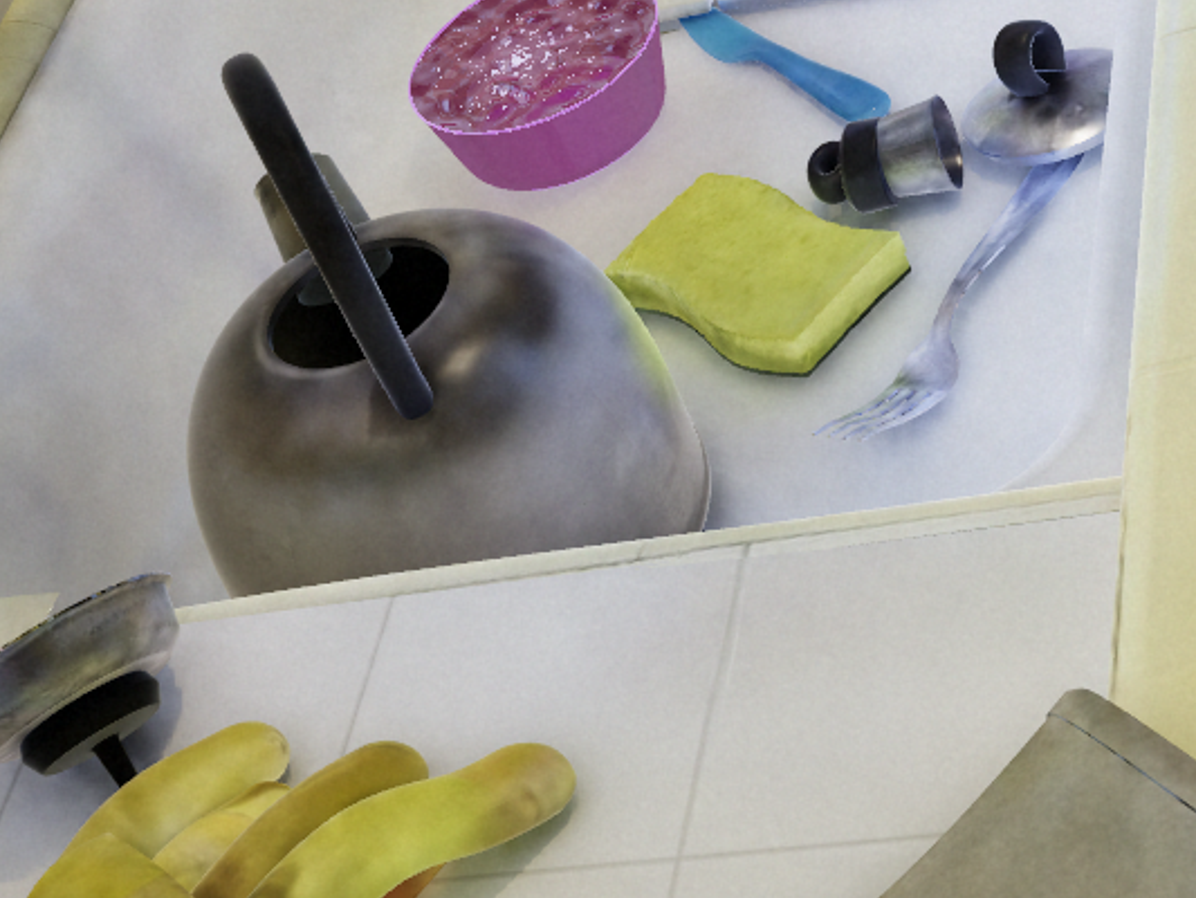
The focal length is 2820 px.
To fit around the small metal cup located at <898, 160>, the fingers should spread 0.037 m.
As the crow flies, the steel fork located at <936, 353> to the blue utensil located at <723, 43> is 0.277 m.
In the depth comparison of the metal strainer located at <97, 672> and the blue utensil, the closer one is the metal strainer.
